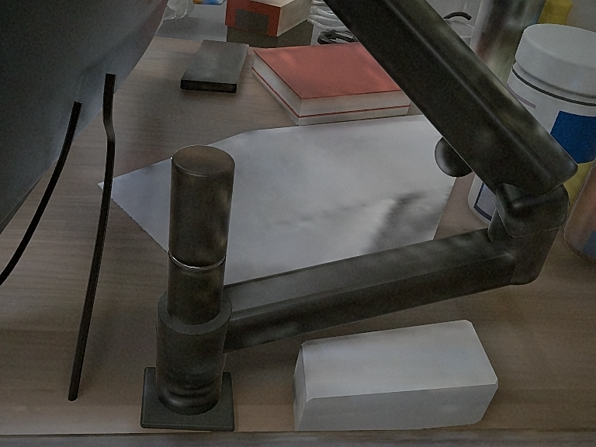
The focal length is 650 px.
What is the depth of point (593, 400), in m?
0.532
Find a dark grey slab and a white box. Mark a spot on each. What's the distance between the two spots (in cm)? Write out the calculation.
Dark grey slab: at (220, 57), depth ≈ 94.7 cm
White box: at (455, 379), depth ≈ 46.5 cm
Gap in the image plane ≈ 41.7 cm
Depth gap = 94.7 - 46.5 = 48.2 cm
Straight-line distance = sqrt(gap in the image plane^2 + depth gap^2) = sqrt(41.7^2 + 48.2^2) = 63.7 cm
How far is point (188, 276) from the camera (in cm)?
38.7
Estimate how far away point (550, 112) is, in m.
0.622
